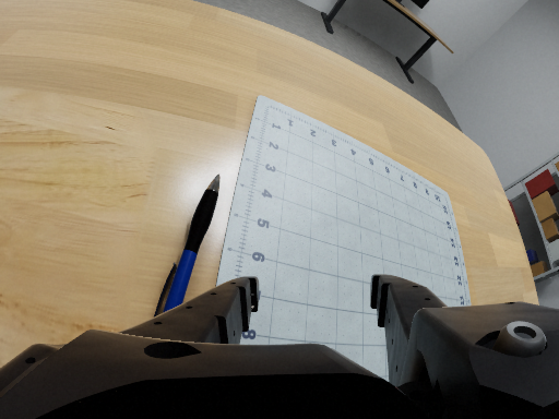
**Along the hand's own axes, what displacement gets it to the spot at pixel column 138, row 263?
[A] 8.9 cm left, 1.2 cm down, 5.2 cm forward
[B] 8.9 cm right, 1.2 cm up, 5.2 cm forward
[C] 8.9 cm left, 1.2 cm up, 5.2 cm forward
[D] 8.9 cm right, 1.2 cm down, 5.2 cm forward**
A

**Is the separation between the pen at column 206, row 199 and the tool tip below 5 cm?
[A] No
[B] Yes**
A

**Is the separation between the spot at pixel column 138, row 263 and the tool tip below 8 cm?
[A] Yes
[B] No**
B

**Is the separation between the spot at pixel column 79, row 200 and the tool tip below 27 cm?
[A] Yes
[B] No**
A

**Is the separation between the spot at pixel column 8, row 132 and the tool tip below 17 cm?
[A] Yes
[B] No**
B

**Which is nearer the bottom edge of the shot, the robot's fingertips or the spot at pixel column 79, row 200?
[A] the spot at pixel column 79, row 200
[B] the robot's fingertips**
B

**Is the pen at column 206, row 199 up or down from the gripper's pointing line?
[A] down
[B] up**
B

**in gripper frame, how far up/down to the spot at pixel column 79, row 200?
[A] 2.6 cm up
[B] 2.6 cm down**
A

